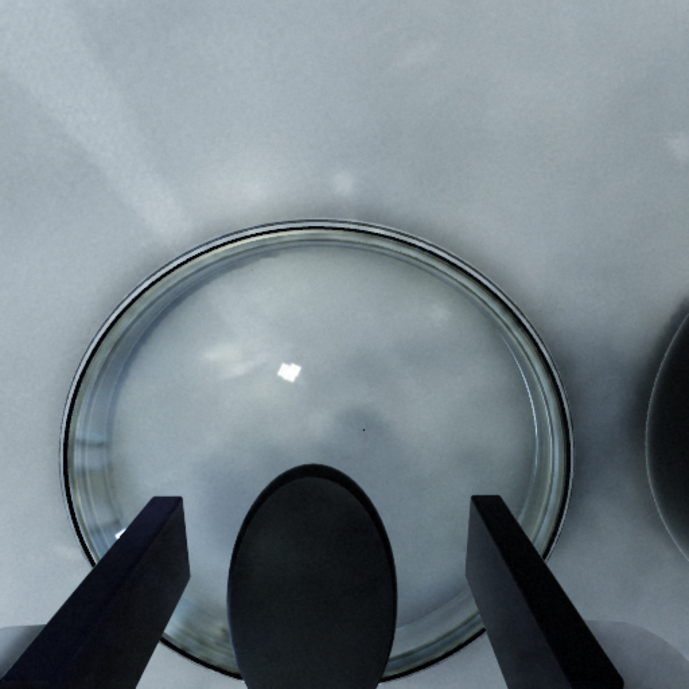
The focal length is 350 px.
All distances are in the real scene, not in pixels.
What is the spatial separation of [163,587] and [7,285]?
0.11 meters

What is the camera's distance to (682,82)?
0.11 m

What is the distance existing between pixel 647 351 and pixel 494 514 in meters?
0.10

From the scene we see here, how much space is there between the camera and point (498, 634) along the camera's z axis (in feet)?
0.21

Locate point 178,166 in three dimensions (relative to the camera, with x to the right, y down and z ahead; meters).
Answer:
(-0.052, -0.056, 0.111)

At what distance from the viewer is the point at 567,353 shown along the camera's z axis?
0.412ft

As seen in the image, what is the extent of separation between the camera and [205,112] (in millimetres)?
109

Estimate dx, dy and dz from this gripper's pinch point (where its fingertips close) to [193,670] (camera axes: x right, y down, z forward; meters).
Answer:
(-0.059, 0.092, 0.059)

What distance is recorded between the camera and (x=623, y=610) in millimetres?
147

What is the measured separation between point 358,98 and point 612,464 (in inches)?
6.21

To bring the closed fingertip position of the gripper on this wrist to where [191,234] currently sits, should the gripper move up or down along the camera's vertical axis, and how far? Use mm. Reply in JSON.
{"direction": "up", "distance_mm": 80}

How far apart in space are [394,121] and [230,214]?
0.06 metres

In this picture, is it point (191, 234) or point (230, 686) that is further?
point (230, 686)

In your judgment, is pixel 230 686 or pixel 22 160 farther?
pixel 230 686

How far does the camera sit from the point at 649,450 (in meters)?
0.12

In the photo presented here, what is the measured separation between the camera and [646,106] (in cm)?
11.1

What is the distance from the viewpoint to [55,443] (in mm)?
127

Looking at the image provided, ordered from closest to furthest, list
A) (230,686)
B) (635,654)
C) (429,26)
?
(635,654) < (429,26) < (230,686)

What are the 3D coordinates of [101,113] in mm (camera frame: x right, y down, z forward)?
(-74, -70, 108)

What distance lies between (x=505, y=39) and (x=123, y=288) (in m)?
0.14

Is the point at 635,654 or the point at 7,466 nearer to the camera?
the point at 635,654

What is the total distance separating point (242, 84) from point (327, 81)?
0.084ft

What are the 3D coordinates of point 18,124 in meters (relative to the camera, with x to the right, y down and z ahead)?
(-0.100, -0.067, 0.108)

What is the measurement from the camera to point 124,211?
0.11m

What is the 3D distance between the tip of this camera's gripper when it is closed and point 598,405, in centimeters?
10.8

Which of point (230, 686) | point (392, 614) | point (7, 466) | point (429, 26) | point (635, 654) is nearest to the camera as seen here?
point (635, 654)

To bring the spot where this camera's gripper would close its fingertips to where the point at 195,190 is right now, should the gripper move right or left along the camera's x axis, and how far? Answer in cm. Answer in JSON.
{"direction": "left", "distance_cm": 4.3}
